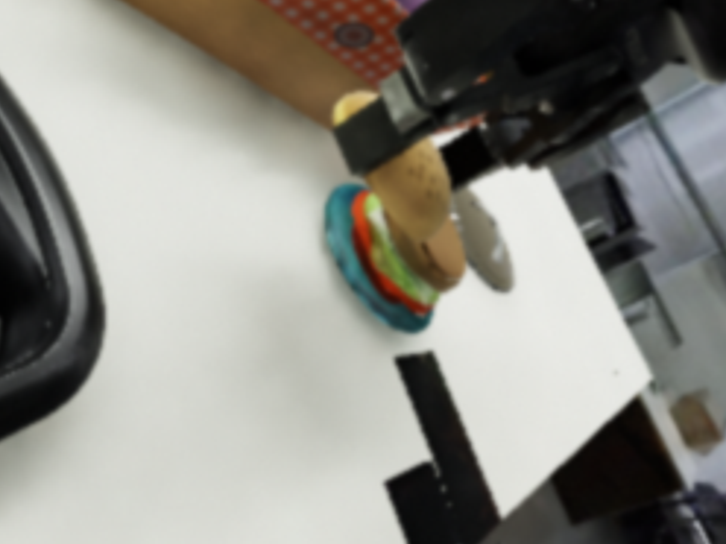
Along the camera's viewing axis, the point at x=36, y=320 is 0.185 m out.
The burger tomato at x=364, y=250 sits 0.370 m from the camera.
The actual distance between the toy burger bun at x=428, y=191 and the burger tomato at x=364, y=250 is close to 0.118 m.
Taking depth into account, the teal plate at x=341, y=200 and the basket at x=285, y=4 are 0.113 m apart.
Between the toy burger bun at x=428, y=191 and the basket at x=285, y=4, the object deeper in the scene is the basket.
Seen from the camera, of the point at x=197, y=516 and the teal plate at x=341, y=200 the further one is the teal plate at x=341, y=200.
